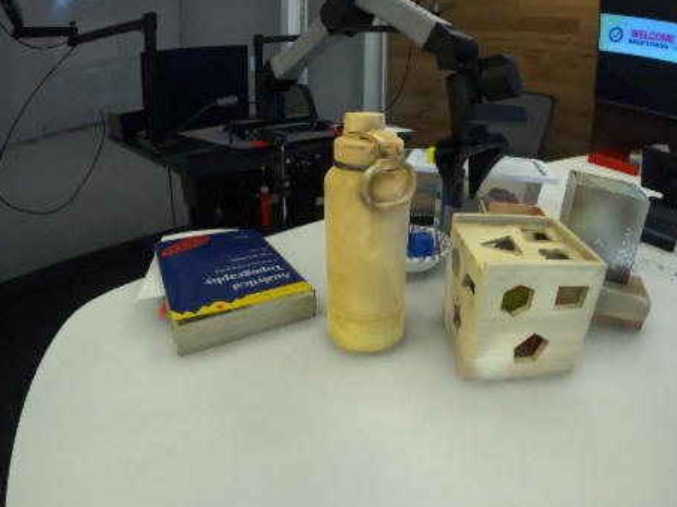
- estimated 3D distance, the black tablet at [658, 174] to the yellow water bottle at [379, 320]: 1153 millimeters
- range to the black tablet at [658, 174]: 993 millimeters
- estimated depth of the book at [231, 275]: 542 millimeters
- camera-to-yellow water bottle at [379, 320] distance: 438 millimeters
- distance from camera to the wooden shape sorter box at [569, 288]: 410 millimeters
